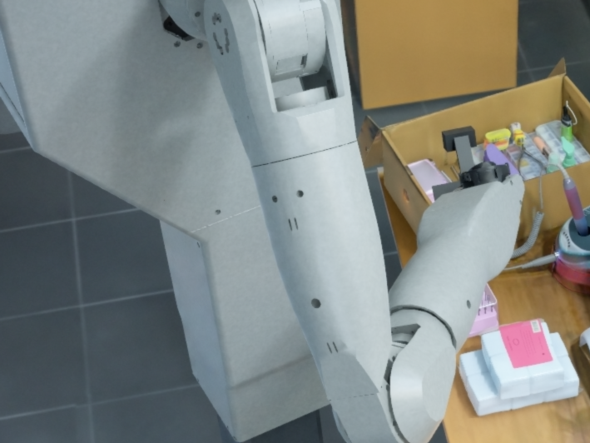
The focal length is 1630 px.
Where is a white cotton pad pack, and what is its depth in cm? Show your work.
Pixel: (519, 350)
Edges: (488, 370), (553, 347)
Apparent size = √((553 - 488)² + (370 - 347)²) = 69 px
Actual size ≈ 9.8 cm
Depth = focal length · actual size / apparent size = 1630 · 9.8 / 69 = 231.5 cm
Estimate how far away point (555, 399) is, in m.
2.331
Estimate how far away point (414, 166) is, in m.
2.658
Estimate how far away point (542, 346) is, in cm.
231.9
